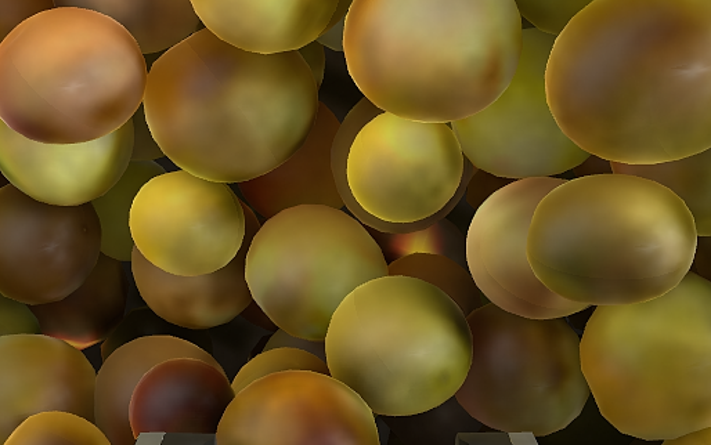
[request] Is the surface at 696,436 at a shallower depth than the oval olive-yellow fruit at 653,102? (Y/N)
[reply] N.
[request] Not the pixel distance, the real one: how far is the surface at 411,33 from the oval olive-yellow fruit at 653,102 in cm? Digits only.
[reply] 4.6
[request] Is the surface at 31,176 or the surface at 411,33 the nearer one?
[reply] surface at 411,33
[request] Determine whether the surface at 199,289 is located at a distance greater than 15 cm from the camera. (Y/N)
[reply] Y.
[request] What's the straight distance from the surface at 696,436 over to the surface at 107,42 in cm? Digits only.
[reply] 14.6
[request] Estimate how far from the lens the surface at 58,141 is. Use cm. Digits only.
[reply] 21.6
[request] Estimate the camera's range to the surface at 107,42. Use cm. Digits only.
[reply] 21.3
[request] depth from camera for the surface at 215,416
Use cm. Digits only.
[reply] 22.4
